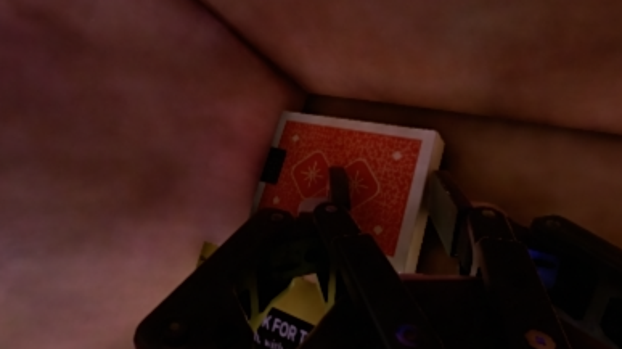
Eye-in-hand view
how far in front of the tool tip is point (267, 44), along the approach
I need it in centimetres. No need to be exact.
The gripper's remaining advance to be level with point (267, 44) is 3 cm.

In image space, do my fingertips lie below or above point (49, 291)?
In the camera image, the fingertips are above point (49, 291).

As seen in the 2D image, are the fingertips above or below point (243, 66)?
The fingertips appear below point (243, 66) in the 2D image.

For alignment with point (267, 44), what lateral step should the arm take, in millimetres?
The lateral shift required before the jaws line up with point (267, 44) is 56 mm to the left.

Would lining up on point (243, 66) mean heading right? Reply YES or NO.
NO

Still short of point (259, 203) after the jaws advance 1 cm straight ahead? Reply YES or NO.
YES

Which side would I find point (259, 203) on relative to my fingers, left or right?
To center on point (259, 203), the arm must translate left.

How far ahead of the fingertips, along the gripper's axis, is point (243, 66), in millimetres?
The approach-axis offset between the TCP and point (243, 66) is 26 mm.

